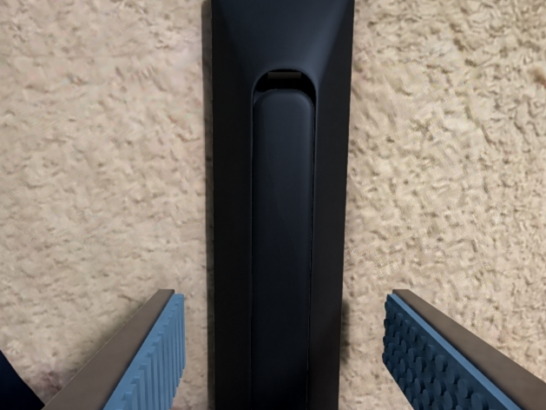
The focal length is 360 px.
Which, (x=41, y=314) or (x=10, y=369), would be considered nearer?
(x=41, y=314)

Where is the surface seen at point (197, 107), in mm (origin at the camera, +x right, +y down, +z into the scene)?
(-26, -33, 120)

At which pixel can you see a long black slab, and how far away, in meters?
[322,17], 0.106 meters

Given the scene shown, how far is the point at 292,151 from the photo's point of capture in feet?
0.345

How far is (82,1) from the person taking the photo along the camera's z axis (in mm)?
114

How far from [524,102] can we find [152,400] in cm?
14.3

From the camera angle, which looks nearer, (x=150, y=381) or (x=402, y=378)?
(x=150, y=381)

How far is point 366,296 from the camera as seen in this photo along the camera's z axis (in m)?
0.131

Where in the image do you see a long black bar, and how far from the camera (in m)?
(271, 283), 0.109 m

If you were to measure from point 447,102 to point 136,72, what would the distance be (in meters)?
0.105

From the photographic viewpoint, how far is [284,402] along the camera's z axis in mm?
114

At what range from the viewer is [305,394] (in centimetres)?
11.4

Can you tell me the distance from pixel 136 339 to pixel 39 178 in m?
0.079

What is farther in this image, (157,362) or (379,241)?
(379,241)

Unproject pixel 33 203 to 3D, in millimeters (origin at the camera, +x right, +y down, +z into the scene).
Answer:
(-83, 0, 120)

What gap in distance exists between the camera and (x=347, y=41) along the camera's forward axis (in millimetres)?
111

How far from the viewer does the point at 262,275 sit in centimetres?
10.9

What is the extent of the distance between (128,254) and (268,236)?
0.053 meters

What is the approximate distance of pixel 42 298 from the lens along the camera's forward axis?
12.4 centimetres
